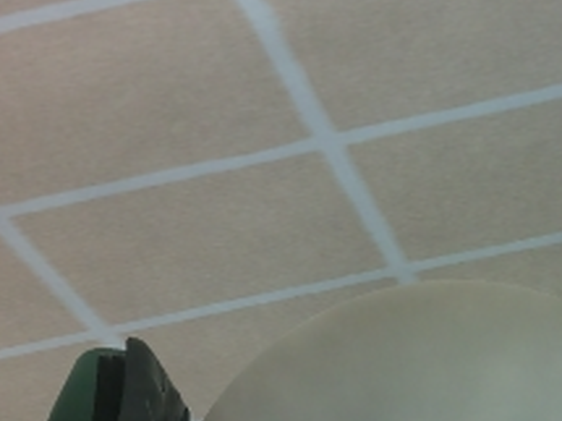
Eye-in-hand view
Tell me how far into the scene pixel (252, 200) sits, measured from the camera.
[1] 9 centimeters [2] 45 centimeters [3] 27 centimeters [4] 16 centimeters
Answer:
3
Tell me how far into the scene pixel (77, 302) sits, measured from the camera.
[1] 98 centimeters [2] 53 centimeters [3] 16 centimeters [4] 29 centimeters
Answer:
4
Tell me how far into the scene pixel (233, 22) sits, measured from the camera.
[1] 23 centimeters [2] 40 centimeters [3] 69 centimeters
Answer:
1
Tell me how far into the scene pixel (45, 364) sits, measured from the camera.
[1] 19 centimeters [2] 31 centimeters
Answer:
2
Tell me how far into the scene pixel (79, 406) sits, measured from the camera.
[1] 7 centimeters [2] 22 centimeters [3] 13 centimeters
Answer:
3
